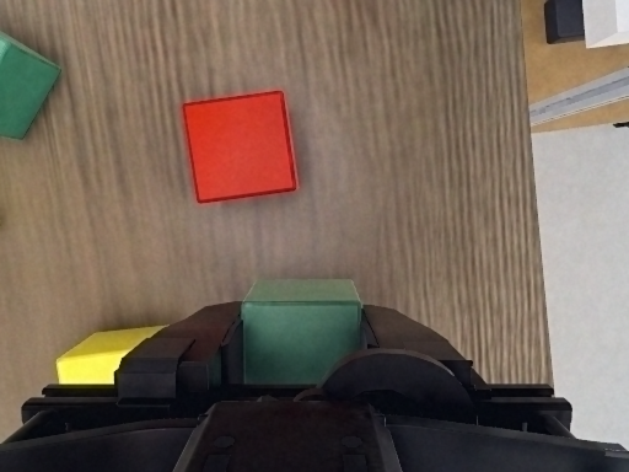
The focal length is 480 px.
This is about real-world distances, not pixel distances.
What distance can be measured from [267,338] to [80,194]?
9.5 centimetres

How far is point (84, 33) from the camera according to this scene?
16.4cm

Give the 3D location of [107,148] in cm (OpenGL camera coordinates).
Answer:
(-7.2, 3.0, -16.8)

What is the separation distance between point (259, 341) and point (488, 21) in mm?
131

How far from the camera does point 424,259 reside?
17.2cm

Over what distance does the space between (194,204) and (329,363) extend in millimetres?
80

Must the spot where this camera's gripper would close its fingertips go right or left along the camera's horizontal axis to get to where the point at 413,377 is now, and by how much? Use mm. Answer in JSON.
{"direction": "right", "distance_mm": 19}

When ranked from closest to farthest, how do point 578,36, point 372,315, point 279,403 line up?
point 279,403
point 372,315
point 578,36

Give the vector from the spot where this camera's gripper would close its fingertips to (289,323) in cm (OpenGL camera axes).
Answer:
(-0.3, 0.8, 1.8)

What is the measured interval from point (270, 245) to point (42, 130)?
0.088 metres

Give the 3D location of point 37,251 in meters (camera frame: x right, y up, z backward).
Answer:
(-0.098, -0.005, -0.171)

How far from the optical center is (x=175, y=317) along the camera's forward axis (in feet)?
0.569

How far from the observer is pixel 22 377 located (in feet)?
0.575

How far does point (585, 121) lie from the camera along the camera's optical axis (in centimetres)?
70.8

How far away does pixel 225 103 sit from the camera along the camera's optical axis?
13.7 cm

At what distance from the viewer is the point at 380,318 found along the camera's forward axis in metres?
0.120

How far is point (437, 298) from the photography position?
17.3 centimetres

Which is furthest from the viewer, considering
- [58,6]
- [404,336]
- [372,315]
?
[58,6]

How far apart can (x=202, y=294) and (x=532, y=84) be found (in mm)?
682

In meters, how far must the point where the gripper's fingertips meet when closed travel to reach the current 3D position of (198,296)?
0.053

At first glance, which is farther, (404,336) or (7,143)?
(7,143)

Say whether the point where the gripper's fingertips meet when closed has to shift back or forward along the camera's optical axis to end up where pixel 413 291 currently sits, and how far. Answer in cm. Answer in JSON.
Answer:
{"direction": "forward", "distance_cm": 3.7}

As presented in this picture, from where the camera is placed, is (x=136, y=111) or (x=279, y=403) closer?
(x=279, y=403)

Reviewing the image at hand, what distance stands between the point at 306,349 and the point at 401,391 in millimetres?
44

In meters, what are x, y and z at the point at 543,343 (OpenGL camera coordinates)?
(0.083, -0.039, -0.175)

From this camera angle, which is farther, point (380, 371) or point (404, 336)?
point (404, 336)

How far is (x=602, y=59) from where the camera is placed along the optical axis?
70.0cm
